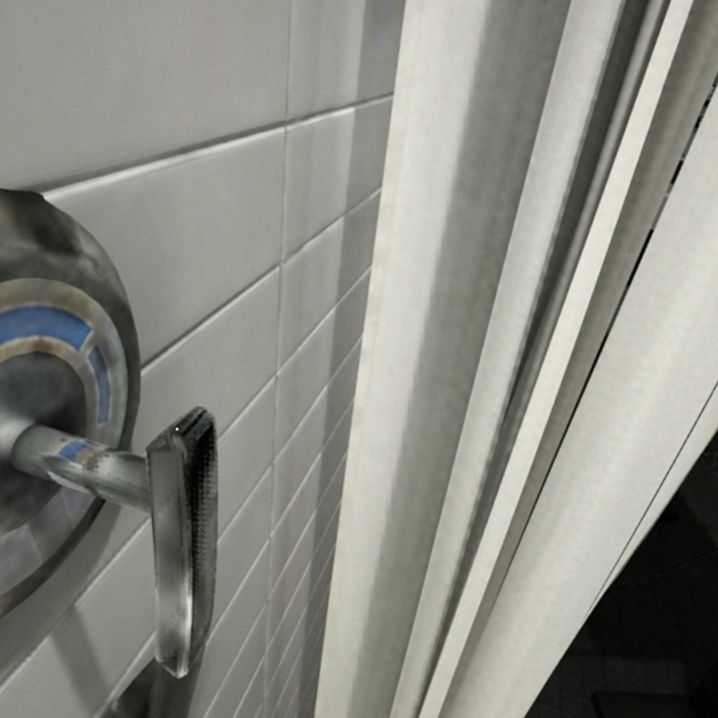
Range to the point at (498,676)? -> around 52.0 cm
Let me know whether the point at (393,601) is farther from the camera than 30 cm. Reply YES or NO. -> YES
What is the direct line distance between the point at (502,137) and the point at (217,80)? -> around 21.9 cm
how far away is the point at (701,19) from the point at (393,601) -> around 54.1 cm
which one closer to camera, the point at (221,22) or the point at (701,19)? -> the point at (221,22)
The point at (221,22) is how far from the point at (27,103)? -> around 9.9 cm
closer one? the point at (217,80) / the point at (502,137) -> the point at (217,80)
